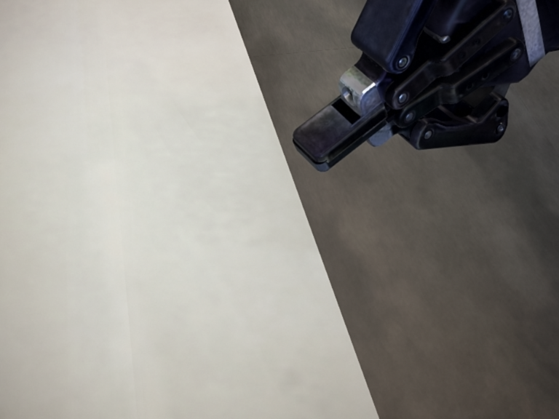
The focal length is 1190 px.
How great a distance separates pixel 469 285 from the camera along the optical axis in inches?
61.87

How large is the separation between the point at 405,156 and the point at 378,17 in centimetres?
129.6

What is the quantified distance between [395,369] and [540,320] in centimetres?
21.2

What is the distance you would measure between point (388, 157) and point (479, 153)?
139 mm

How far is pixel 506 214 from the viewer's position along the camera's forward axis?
1.685 meters

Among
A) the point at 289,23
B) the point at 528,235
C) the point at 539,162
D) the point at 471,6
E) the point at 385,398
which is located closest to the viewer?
the point at 471,6

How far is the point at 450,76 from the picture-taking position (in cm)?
51.8

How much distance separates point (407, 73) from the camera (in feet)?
1.654

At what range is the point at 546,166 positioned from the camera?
1773 mm

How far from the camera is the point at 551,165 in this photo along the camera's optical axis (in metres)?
1.776

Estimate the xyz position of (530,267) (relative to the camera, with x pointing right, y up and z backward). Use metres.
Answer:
(0.338, -0.078, -1.603)

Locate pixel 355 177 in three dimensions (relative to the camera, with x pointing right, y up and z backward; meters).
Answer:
(0.111, 0.047, -1.739)

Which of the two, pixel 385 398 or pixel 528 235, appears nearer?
pixel 385 398

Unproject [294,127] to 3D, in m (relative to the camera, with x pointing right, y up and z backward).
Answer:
(0.023, 0.125, -1.826)

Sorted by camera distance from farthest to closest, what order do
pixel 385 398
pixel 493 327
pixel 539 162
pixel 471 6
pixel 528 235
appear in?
pixel 539 162
pixel 528 235
pixel 493 327
pixel 385 398
pixel 471 6

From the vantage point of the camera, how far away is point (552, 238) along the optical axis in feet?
5.414

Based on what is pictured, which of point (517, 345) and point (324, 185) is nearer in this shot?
point (517, 345)

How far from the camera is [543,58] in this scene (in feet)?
6.564

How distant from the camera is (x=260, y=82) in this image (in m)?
1.917

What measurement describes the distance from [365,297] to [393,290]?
1.55 inches

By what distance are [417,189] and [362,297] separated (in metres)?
0.243

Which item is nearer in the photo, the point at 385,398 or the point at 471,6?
the point at 471,6

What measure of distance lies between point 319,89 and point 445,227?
0.370 metres
